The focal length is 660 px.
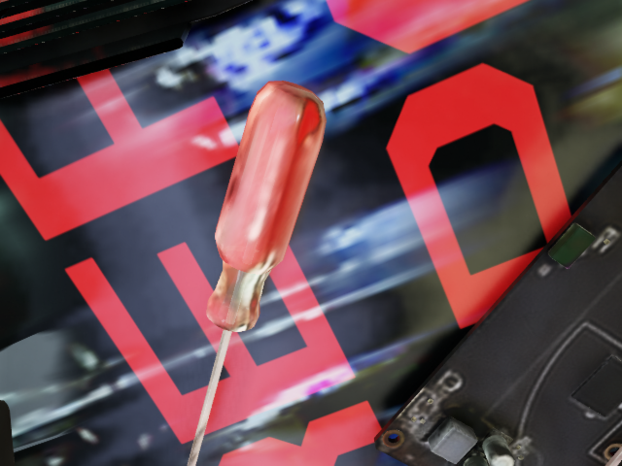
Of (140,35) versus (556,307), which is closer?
(140,35)

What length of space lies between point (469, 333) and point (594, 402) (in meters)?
0.039

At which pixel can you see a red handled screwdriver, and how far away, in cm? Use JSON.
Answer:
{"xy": [261, 193], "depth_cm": 13.3}

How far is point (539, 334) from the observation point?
0.521 ft

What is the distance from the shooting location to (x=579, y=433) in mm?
172

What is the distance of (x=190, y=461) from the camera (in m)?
0.167

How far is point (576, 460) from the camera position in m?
0.175

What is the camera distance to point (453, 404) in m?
0.166

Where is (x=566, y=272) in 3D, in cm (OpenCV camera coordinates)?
(5.8, 0.9, 15.2)

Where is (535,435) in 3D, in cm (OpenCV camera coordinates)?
(5.8, 5.2, 17.1)

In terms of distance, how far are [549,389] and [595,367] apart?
12 millimetres

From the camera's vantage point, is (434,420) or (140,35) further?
(434,420)

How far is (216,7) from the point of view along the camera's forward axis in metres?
0.127

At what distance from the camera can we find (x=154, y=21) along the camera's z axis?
12.8cm

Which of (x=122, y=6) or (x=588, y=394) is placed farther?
(x=588, y=394)

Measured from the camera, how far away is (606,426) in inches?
6.73

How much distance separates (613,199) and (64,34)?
0.115 meters
